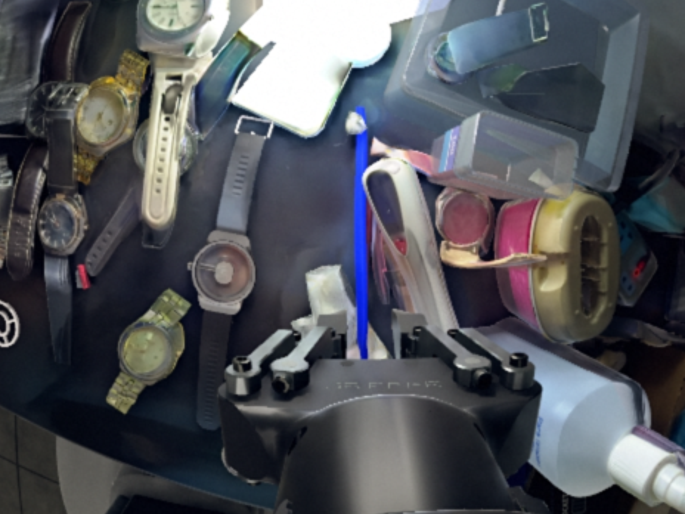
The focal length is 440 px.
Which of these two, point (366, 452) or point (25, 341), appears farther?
point (25, 341)

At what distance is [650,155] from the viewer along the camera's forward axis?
1.611ft

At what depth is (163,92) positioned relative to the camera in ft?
0.892

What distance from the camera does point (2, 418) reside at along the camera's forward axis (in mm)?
858

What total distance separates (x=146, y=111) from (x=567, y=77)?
0.333 meters

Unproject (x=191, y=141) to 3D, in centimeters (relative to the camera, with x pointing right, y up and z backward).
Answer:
(-10.5, 7.9, -28.5)

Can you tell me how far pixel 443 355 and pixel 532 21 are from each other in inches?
8.53

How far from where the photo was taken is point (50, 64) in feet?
0.872

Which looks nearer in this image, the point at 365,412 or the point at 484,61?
the point at 365,412

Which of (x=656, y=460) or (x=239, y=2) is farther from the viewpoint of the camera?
(x=239, y=2)

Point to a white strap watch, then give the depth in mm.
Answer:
(185,30), 249 mm

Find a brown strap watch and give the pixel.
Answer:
(22, 223)

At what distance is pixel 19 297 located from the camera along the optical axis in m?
0.292

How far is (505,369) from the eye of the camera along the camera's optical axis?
11.3 centimetres

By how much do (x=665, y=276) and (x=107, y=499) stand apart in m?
0.986

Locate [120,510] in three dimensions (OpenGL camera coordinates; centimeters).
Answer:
(-33.1, -37.8, -52.3)

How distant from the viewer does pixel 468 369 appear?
0.378ft

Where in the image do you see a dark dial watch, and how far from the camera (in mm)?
(59, 241), 282 mm

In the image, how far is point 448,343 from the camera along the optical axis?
13.5 centimetres

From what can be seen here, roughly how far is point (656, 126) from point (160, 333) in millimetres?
641
